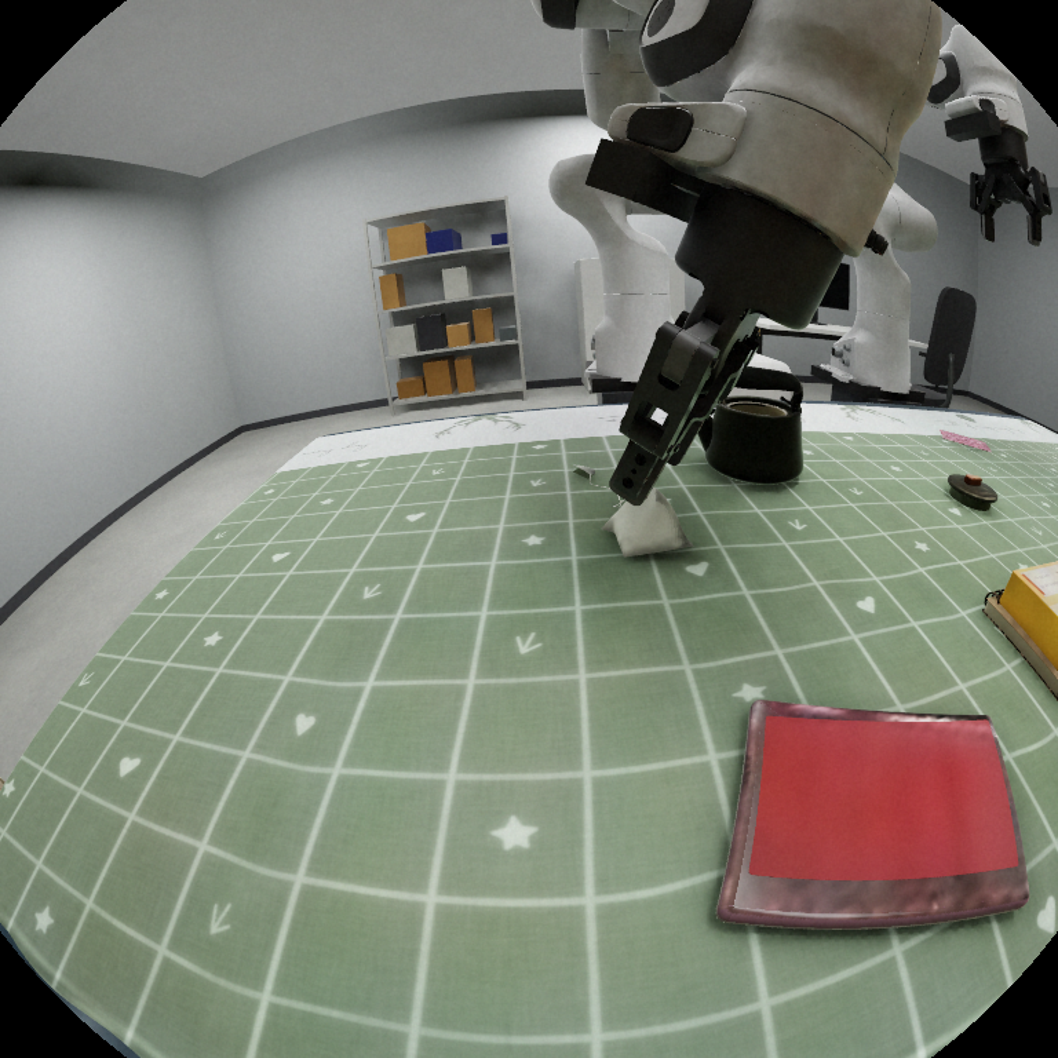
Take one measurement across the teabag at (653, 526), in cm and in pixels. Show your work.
Physical size ≈ 4.0 cm
Endpoints: (619, 545), (676, 515)
Apparent size = √((676 − 619)² + (545 − 515)²) = 64 px
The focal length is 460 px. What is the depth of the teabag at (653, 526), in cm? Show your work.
Distance = focal length × physical size ÷ apparent size = 460 × 4.0 ÷ 64 = 28.8 cm
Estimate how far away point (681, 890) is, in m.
0.107
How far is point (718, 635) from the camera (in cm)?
21.0
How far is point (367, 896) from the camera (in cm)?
11.1
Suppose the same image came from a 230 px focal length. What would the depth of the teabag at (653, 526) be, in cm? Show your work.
Distance = focal length × physical size ÷ apparent size = 230 × 4.0 ÷ 64 = 14.4 cm
